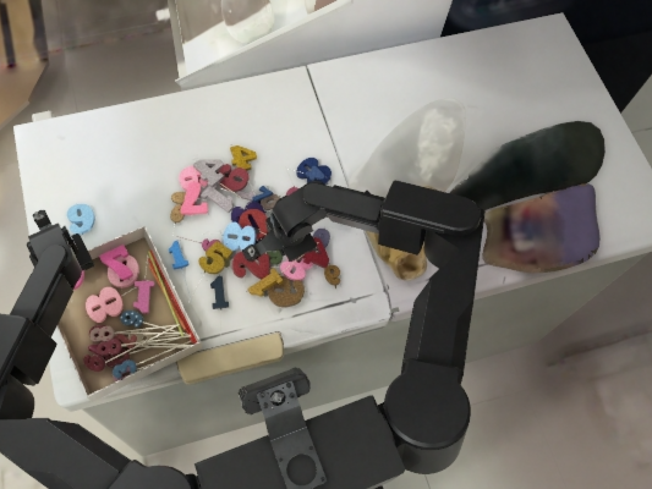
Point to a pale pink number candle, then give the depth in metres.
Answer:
[111, 278], 1.446 metres

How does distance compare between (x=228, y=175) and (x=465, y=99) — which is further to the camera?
(x=465, y=99)

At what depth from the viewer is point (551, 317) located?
83.30 inches

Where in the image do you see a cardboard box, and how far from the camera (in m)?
(92, 385), 1.361 m

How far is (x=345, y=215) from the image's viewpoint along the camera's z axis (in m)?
1.237

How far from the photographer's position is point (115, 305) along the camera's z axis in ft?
4.666

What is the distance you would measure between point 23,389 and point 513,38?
145.8 cm

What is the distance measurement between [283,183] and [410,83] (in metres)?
0.438

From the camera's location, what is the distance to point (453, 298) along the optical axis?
1087 millimetres

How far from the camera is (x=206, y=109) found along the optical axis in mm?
1661

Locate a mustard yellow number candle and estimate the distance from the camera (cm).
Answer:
[262,286], 145.8 cm

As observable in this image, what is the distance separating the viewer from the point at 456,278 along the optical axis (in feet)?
3.648

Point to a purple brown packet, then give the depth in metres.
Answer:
(521,235), 1.559 metres

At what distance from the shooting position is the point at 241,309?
145.4cm

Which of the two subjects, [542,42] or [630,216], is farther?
[542,42]

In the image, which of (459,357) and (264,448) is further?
(459,357)

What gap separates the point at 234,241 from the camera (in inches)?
58.89

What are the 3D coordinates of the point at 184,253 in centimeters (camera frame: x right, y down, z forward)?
(-31.3, 2.0, 149.8)

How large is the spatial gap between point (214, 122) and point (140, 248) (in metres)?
0.369

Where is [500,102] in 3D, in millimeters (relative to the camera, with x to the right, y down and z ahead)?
(441, -360, 1736)

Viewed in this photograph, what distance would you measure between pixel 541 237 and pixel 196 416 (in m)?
1.035
